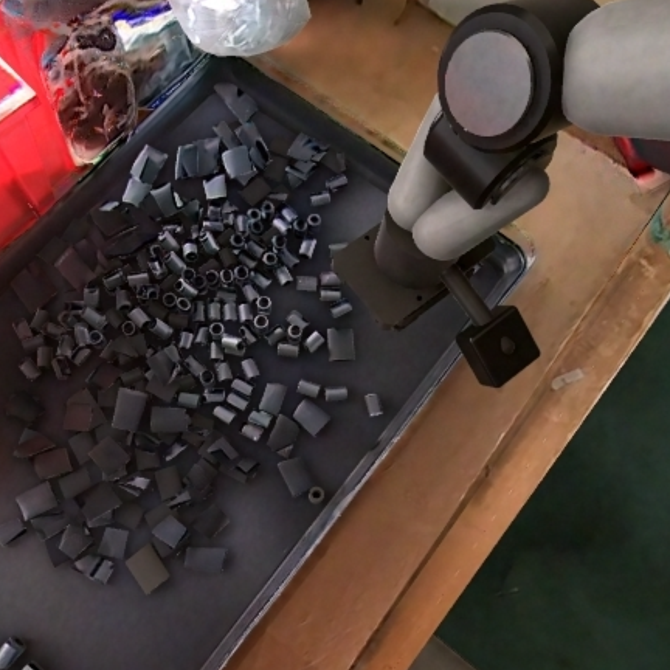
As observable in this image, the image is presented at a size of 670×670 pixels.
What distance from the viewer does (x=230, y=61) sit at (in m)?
0.696

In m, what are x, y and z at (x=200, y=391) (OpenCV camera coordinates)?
(-0.125, 0.053, 0.594)

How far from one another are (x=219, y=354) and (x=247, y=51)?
299 mm

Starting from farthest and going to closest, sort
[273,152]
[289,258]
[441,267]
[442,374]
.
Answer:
[273,152], [289,258], [442,374], [441,267]

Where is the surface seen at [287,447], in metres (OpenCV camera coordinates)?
(-0.043, 0.101, 0.578)

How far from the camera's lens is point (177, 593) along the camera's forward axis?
0.533m

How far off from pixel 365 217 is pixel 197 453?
287 mm

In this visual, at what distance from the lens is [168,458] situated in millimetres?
567

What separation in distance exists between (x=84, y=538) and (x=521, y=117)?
0.463 metres

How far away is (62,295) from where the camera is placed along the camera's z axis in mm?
617

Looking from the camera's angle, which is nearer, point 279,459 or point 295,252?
point 279,459

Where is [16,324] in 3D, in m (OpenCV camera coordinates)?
(-0.298, -0.009, 0.590)

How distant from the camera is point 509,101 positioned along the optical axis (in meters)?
0.304

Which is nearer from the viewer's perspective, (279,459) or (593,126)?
(593,126)

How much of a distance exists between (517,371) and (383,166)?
1.000 feet

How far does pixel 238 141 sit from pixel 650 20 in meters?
0.477

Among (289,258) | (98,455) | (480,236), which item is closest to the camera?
(480,236)

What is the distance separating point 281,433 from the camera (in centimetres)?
58.1

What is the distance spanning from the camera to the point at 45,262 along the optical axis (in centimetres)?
62.8

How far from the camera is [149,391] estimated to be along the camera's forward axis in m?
0.575

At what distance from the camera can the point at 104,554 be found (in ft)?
1.754

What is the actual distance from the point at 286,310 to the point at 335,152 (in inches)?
7.12

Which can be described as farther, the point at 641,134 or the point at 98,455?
the point at 98,455
